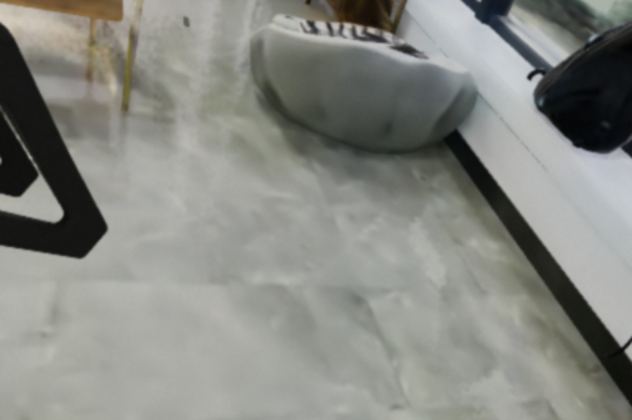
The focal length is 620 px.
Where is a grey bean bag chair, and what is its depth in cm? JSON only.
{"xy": [388, 82], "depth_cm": 216.0}
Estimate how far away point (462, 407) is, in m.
1.50
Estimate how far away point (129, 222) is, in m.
1.67
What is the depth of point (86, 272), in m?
1.48
